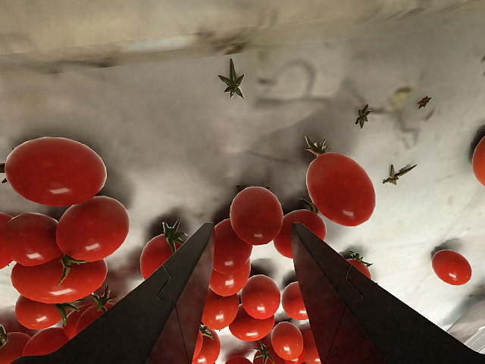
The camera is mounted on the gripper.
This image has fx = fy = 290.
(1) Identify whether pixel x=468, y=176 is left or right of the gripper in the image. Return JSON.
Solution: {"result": "right"}
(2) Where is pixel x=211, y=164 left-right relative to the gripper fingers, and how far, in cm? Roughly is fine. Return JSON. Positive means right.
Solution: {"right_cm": -2}
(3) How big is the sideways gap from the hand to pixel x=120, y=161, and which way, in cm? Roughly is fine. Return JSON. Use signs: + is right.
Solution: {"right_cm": -6}
